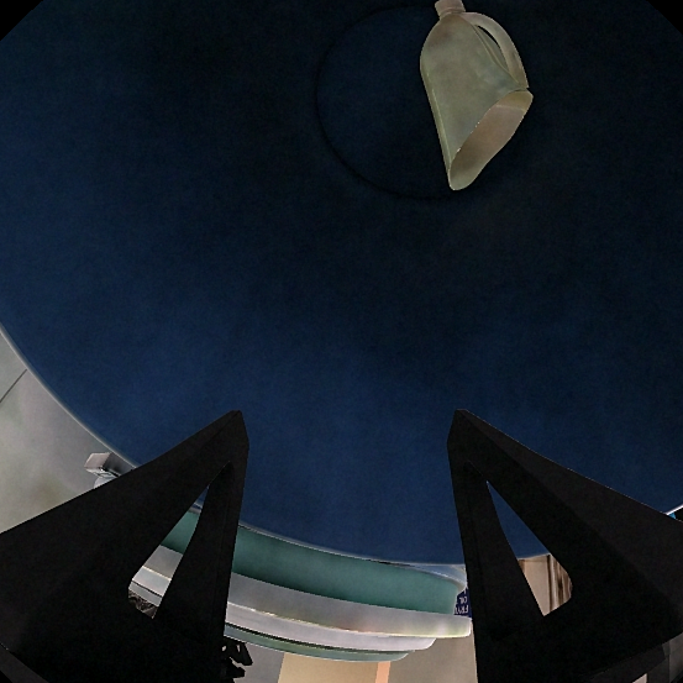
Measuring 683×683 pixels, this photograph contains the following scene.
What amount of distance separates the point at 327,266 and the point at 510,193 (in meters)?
0.316

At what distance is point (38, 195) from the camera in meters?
0.097

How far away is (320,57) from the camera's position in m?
0.369

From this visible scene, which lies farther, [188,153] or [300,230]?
[300,230]

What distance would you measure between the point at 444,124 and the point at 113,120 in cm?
36.8

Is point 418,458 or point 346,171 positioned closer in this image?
point 418,458

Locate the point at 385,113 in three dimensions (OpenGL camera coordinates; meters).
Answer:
(0.070, 0.370, -0.426)

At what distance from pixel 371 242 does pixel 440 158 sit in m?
0.250

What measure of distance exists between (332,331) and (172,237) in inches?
5.28

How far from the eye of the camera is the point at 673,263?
0.147m

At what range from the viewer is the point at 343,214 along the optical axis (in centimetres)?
38.2

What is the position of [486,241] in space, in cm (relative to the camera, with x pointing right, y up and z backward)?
(17.7, 12.5, -35.7)

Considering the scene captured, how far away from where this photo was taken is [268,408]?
0.181 metres

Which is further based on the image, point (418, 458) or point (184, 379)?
point (418, 458)

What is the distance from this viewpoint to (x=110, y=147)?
13.3cm

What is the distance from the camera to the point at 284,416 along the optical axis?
18.2 cm

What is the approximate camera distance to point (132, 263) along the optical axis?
153 millimetres
